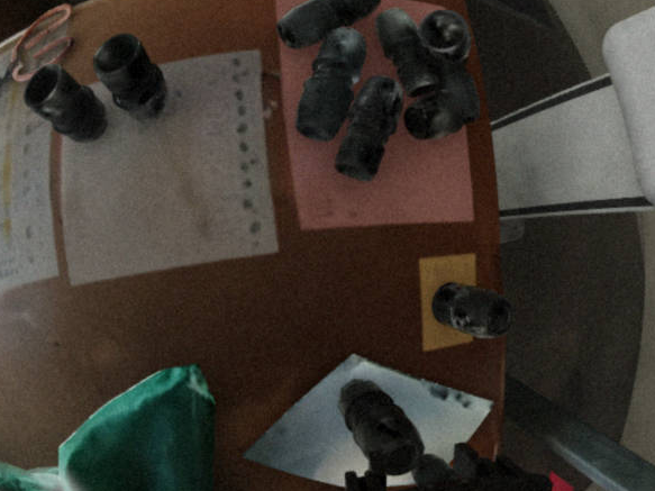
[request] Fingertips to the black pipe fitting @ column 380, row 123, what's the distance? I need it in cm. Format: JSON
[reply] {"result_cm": 25.8}
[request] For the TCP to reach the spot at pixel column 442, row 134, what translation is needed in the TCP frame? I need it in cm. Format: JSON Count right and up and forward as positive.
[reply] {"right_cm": 5.0, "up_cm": 26.0, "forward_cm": 7.7}
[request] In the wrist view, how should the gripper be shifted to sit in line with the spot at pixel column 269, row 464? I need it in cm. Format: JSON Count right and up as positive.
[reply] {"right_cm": -11.9, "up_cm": -6.3}
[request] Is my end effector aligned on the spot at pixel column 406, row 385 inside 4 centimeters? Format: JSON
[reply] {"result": true}
